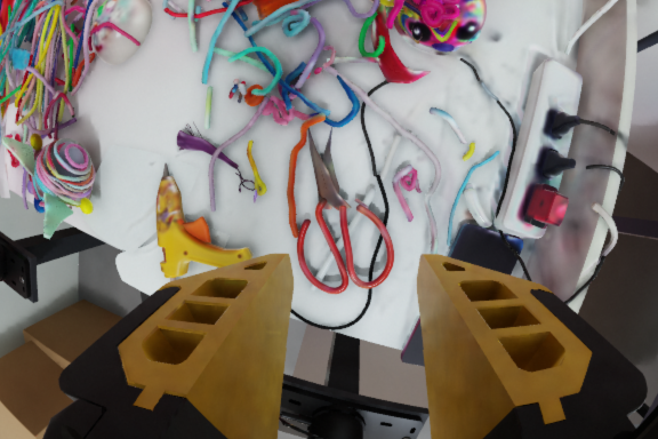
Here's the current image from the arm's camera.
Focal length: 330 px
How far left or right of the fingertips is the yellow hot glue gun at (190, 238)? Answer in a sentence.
I need to move sideways to line up with the yellow hot glue gun at (190, 238), and the move is 6.8 inches to the left.
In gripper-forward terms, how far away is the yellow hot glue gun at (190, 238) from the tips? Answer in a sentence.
Projected onto the approach axis, the distance from the fingertips to the yellow hot glue gun at (190, 238) comes to 6.6 inches.
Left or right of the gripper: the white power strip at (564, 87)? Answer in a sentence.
Relative to the gripper, the white power strip is on the right.
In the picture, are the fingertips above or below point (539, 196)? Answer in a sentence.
In the picture, the fingertips are below point (539, 196).
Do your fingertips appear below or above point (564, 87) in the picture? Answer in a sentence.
In the picture, the fingertips are below point (564, 87).
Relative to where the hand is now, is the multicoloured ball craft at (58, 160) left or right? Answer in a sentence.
To center on the multicoloured ball craft at (58, 160), the arm must translate left.
